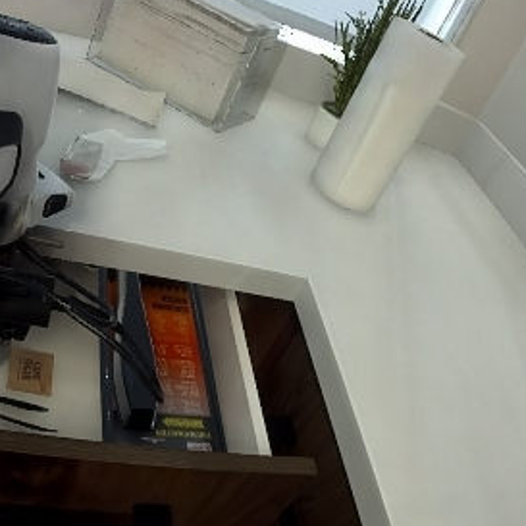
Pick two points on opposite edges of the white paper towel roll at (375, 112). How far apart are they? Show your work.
Actual span ≈ 10.7 cm
Edge pixels: (350, 97), (416, 136)
Span in the image = √((416 − 350)² + (136 − 97)²) = 77 px
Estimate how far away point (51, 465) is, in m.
0.46
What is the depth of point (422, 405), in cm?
60.0
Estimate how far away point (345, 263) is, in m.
0.74
